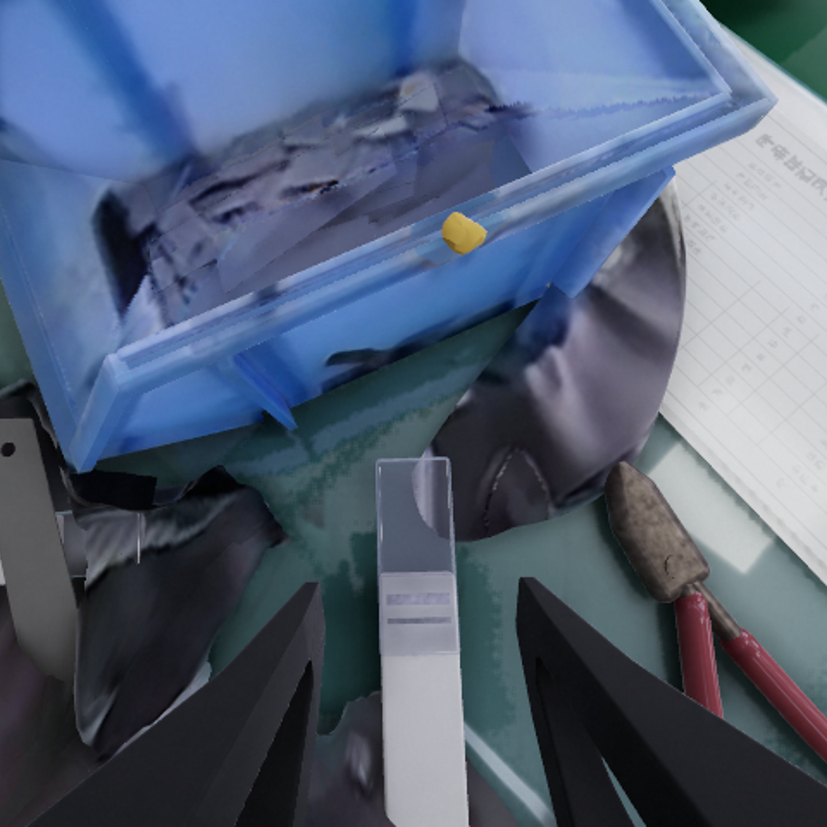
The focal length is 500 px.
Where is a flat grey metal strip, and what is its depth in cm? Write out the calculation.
Position in the image: (31, 507)
Edge pixels: (4, 418), (59, 678)
Size in pixels = sqrt((59 - 4)^2 + (678 - 418)^2) = 266 px
Physical size: about 7.9 cm
Distance = focal length * physical size / size in pixels = 500 * 7.9 / 266 = 14.8 cm
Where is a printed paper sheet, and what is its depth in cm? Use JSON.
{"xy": [796, 547], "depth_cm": 15.0}
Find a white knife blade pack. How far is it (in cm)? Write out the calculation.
Position in the image: (407, 562)
Edge pixels: (379, 644), (459, 641)
Size in pixels = sqrt((459 - 379)^2 + (644 - 641)^2) = 80 px
Physical size: about 2.2 cm
Distance = focal length * physical size / size in pixels = 500 * 2.2 / 80 = 13.8 cm
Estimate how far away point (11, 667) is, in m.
0.14
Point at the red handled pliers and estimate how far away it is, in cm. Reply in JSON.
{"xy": [683, 572], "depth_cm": 14.2}
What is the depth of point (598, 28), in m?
0.12
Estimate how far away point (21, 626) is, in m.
0.14
